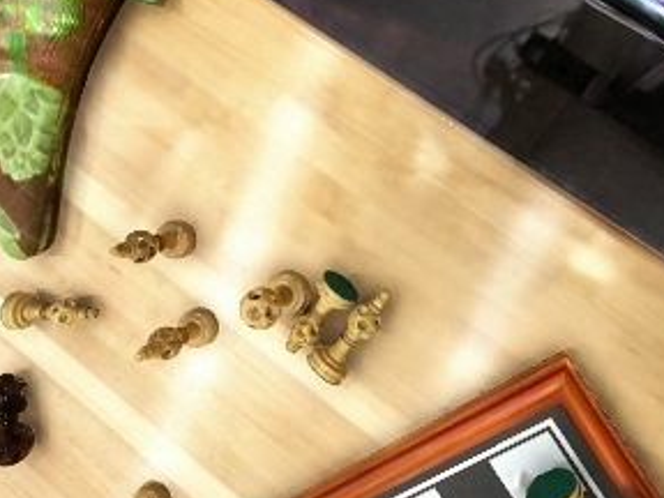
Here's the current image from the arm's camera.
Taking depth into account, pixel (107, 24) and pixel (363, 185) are 0.216 m apart.
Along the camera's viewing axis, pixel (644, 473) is 0.280 m out.
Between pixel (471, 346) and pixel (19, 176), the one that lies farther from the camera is pixel (19, 176).
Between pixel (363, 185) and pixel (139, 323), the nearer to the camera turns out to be pixel (363, 185).
